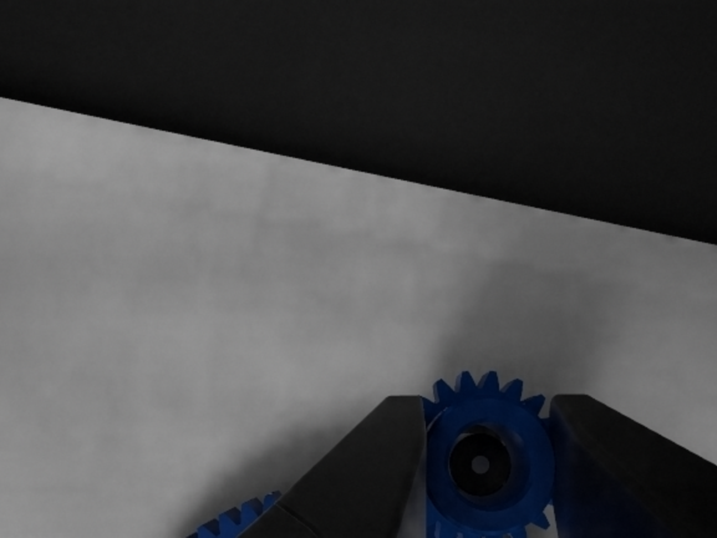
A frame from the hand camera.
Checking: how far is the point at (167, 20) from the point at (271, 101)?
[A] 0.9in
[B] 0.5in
A

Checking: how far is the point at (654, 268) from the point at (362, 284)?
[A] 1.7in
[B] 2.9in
A

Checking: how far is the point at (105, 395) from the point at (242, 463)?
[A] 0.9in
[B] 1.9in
A

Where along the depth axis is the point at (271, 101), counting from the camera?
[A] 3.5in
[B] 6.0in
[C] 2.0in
B

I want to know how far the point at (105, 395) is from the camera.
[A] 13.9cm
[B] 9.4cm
A

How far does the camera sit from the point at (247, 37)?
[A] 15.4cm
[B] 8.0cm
A

